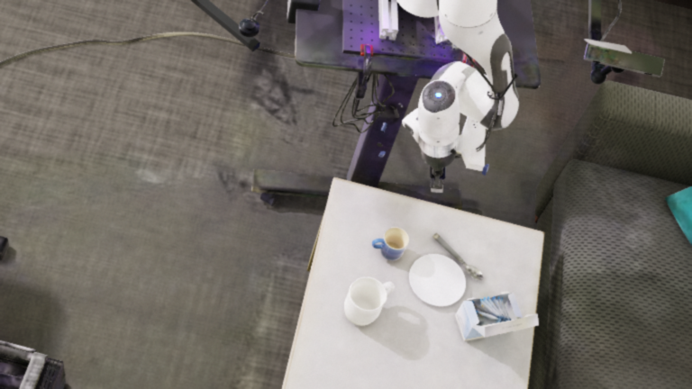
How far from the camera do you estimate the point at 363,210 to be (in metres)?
2.629

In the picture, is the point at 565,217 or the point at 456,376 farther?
the point at 565,217

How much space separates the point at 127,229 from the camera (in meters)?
2.983

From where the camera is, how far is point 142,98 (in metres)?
3.225

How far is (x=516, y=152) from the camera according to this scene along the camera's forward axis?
3.369 metres

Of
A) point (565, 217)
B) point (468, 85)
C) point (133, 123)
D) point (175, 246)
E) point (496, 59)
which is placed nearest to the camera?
point (496, 59)

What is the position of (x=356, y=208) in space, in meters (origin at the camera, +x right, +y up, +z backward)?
(0.026, -0.035, -2.628)

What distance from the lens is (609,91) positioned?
2.752 meters

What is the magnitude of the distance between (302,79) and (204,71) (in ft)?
1.023

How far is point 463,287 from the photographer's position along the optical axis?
8.355 feet

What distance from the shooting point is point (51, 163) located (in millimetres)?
3051

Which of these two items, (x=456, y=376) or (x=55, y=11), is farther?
(x=55, y=11)

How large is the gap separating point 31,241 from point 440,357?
3.955 ft

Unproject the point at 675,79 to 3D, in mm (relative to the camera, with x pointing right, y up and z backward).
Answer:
(1142, 398, -3657)

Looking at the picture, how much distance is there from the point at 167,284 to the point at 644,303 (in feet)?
4.172

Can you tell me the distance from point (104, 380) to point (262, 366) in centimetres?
41.6

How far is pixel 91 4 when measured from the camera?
3.380 m
